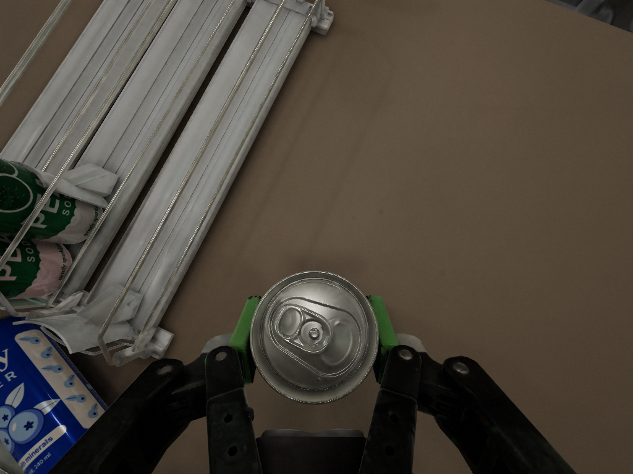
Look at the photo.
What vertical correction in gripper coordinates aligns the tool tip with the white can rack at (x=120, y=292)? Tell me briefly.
You'd move 3.4 cm down.
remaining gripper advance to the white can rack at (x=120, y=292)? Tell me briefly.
Around 6.7 cm forward.
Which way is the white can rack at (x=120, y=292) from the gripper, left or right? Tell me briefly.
Confirmed: left.
